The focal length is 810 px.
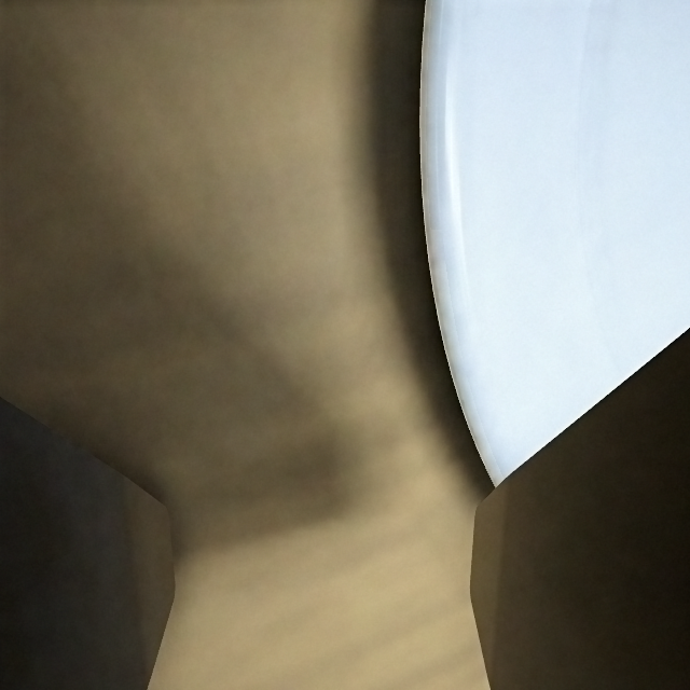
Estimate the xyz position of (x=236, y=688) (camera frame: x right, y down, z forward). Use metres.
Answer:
(-0.014, 0.044, 0.104)

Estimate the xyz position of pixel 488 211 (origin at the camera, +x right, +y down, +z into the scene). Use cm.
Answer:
(1.6, -1.5, 8.8)

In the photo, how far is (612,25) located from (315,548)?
7.7cm

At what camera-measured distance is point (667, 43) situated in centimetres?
10.9

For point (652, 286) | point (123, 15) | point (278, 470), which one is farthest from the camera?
point (652, 286)

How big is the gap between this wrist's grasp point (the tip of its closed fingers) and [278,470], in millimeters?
12

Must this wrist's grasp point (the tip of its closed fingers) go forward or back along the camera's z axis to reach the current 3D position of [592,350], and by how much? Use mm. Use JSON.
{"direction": "forward", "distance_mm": 19}

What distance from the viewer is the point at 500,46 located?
8.4 centimetres

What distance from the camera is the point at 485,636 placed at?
8.1cm

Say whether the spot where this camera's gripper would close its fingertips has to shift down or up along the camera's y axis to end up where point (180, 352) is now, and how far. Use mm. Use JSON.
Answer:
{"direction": "up", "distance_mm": 22}

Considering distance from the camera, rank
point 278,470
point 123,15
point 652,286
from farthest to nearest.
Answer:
point 652,286 > point 278,470 > point 123,15

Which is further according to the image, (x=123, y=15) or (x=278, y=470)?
(x=278, y=470)

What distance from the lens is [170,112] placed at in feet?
0.266

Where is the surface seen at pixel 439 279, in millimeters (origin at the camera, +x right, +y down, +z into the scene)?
(10, -7, 89)

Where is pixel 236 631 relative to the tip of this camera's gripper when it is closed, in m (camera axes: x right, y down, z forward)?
(-0.011, 0.013, 0.011)

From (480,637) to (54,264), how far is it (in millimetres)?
58

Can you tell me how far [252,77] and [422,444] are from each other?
2.06 inches

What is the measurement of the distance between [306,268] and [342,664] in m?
0.056

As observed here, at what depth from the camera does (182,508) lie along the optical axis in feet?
0.305

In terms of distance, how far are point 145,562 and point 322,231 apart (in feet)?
0.134

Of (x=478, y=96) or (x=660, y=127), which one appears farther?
(x=660, y=127)

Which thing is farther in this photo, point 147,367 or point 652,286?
point 652,286

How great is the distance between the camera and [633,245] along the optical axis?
11.6cm

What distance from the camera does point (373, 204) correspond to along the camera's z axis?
96mm

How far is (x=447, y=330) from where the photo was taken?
3.58 inches

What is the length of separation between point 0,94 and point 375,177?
4.1 cm

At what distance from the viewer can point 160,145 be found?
81 millimetres
